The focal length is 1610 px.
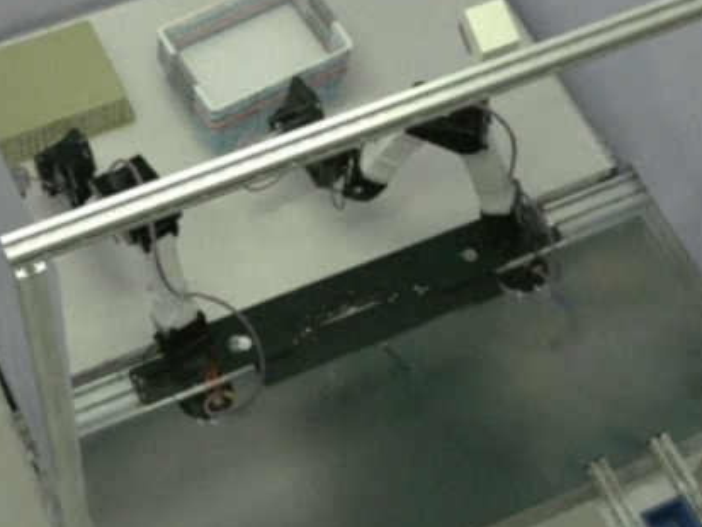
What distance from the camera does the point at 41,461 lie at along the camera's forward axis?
2.615 meters

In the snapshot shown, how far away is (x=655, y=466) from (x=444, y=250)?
51.6 centimetres

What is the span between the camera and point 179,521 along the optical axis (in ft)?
8.474

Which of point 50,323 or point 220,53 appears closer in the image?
point 50,323

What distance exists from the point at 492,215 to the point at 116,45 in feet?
2.681

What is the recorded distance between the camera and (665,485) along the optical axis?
2704 mm

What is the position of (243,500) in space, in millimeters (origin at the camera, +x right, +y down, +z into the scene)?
(-173, 383, 2608)

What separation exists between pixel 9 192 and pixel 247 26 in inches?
48.00

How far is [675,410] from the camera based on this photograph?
274.6 cm

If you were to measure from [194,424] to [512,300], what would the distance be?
60.0 centimetres

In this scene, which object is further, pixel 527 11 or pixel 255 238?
pixel 527 11

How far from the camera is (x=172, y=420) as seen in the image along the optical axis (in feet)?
8.752

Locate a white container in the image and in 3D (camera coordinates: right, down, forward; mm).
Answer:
[284,36], at (-124, -424, 2993)

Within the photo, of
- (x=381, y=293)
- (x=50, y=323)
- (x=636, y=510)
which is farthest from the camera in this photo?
(x=381, y=293)

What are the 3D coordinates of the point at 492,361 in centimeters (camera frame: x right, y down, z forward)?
(24.1, 16.7, 276.6)

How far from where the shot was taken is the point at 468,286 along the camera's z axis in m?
2.835

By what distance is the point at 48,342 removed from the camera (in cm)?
180.1

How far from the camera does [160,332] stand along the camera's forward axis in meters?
2.619
